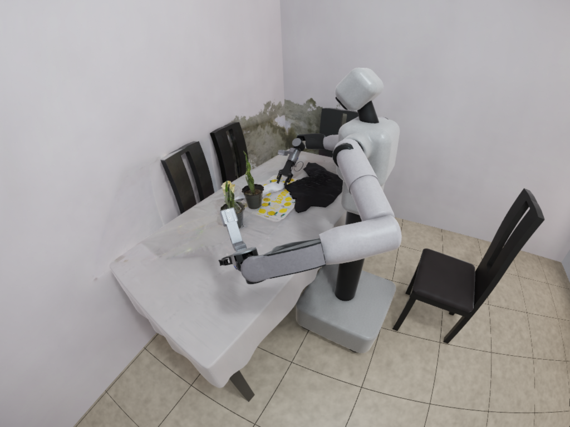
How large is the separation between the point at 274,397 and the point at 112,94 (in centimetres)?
177.9

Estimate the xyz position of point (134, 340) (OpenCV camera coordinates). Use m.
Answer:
(-0.989, 0.838, 1.279)

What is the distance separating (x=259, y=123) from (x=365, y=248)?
1.81 m

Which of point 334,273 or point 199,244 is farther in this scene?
point 334,273

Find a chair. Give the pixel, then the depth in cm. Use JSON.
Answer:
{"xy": [191, 149], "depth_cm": 137.6}

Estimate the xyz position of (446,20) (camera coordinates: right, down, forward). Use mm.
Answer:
(1287, -1540, 1254)

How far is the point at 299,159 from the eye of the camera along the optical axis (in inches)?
73.68

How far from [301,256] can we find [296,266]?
0.084 feet

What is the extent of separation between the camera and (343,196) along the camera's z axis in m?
1.00

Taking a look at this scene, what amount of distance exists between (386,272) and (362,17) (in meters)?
2.17

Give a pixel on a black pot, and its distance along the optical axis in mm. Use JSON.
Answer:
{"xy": [252, 204], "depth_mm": 1295}

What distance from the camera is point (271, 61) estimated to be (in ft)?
6.41

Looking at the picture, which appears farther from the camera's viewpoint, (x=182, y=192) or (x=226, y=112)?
(x=226, y=112)

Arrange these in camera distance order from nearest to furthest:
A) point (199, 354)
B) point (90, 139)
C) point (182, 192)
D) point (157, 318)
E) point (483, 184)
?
point (199, 354), point (157, 318), point (90, 139), point (182, 192), point (483, 184)

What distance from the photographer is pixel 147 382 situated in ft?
3.75

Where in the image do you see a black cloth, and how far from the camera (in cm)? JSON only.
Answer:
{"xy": [310, 189], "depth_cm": 143.5}

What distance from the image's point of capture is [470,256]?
1900mm

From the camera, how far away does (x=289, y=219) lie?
1.24 metres

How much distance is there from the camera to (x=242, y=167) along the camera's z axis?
186.7 centimetres

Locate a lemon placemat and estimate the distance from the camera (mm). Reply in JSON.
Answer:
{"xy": [271, 207], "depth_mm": 1326}

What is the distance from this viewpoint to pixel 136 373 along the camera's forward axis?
3.865 feet
